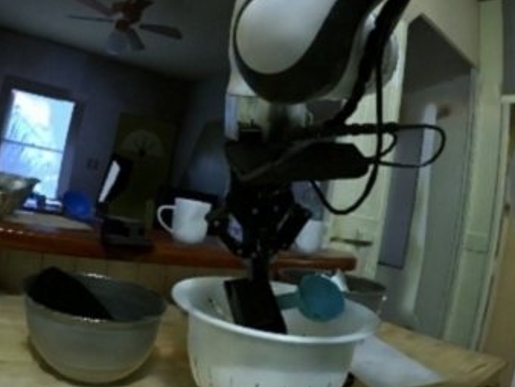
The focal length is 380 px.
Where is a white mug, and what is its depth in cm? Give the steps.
Pixel: (194, 229)
Opposite edges: (177, 243), (185, 199)
Apparent size = sqrt((185 - 177)**2 + (243 - 199)**2) = 45 px
True size ~ 9.9 cm
Depth = focal length * true size / apparent size = 380 * 9.9 / 45 = 83.6 cm
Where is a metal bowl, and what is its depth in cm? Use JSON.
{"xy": [67, 354], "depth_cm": 36.4}
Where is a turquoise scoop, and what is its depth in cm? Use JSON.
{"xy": [328, 296], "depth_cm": 52.2}
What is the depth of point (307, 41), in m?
0.237
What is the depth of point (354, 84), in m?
0.302
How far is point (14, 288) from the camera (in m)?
0.669
